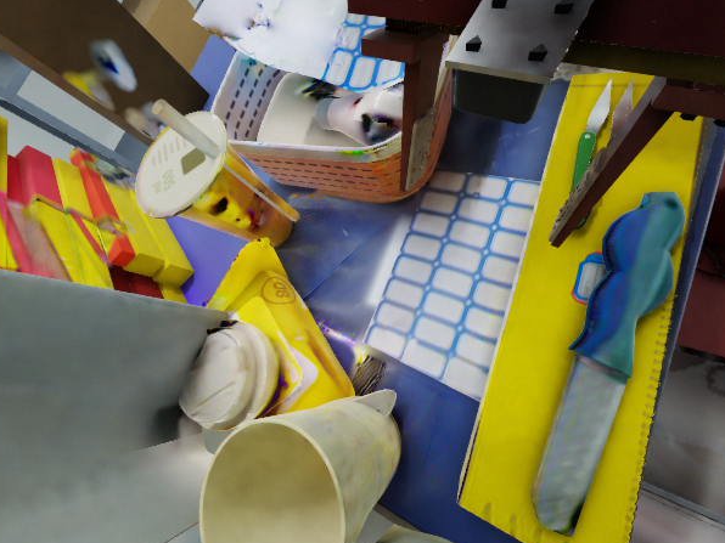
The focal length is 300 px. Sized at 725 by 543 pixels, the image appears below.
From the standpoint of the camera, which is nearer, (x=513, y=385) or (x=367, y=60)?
(x=513, y=385)

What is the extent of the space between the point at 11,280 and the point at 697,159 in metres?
0.401

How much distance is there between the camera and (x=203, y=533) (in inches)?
5.68

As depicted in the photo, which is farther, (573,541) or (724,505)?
(724,505)

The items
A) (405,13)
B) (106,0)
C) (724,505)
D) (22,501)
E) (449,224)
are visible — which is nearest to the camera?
(405,13)

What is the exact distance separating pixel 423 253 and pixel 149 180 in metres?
0.252

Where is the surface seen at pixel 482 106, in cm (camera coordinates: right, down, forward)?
(3.6, -5.0, 9.1)

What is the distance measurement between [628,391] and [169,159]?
0.363 metres

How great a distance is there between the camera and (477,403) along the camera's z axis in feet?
0.803

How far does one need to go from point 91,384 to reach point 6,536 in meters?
0.076

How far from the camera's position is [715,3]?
74 millimetres

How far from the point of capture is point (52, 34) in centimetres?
30.9

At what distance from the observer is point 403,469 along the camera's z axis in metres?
0.249

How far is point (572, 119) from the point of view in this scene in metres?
0.235

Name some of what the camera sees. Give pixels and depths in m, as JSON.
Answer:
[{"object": "knife", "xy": [614, 300], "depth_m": 0.182}, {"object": "white round container", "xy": [225, 360], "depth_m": 0.242}, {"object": "cream tumbler", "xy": [288, 509], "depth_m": 0.194}]

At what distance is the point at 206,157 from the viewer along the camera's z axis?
230 mm

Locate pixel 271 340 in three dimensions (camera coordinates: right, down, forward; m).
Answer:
(-0.083, 0.063, 0.269)

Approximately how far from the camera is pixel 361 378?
0.279 meters
